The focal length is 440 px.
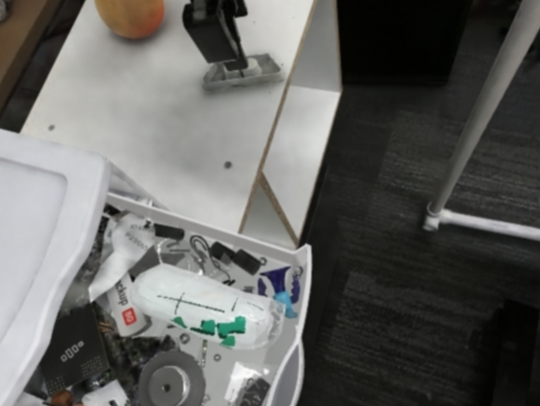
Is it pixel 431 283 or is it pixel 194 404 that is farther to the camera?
pixel 431 283

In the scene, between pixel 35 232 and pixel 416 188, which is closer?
pixel 35 232

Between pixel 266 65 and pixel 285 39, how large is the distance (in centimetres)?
3.9

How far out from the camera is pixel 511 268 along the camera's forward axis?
3.804 ft

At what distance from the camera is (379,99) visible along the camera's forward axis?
140.4 cm

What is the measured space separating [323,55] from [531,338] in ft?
2.64

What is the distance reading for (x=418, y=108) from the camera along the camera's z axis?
1.37m

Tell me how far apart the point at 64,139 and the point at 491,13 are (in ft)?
4.70

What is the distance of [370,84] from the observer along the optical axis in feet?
4.66

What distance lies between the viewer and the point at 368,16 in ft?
3.80

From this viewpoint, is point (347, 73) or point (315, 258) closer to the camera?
point (315, 258)

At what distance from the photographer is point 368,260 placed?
123.8cm

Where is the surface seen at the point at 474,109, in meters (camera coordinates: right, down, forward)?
(0.341, -0.156, 0.734)

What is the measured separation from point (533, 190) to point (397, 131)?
0.41 m

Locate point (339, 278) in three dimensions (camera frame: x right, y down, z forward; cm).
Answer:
(19.5, 21.2, 123.6)

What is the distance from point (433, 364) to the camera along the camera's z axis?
1.12m

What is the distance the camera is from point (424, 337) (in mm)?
1143

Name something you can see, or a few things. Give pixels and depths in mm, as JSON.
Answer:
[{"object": "paper slip", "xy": [128, 233], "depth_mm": 309}, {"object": "peach", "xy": [136, 8], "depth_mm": 494}, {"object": "black circuit board", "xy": [74, 359], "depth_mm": 283}, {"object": "black rectangular block", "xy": [254, 266], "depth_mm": 294}, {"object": "white elongated packet", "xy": [185, 305], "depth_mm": 265}]
